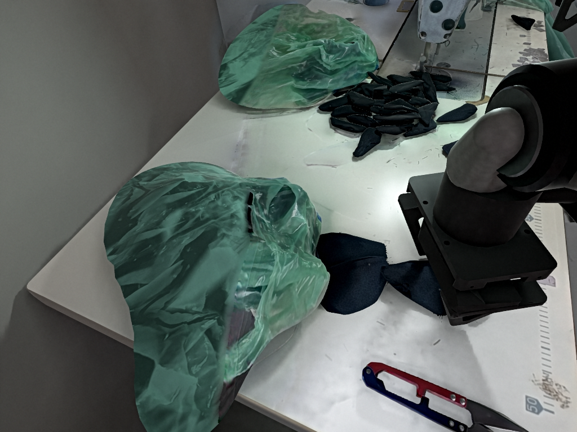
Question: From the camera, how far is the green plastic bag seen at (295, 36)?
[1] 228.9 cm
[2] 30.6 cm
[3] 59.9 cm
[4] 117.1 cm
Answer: [3] 59.9 cm

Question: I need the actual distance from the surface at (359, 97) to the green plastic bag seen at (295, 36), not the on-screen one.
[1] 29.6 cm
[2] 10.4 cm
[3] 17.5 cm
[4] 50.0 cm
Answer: [3] 17.5 cm

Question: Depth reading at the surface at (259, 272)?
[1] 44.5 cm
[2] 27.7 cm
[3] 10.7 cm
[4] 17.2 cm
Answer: [2] 27.7 cm

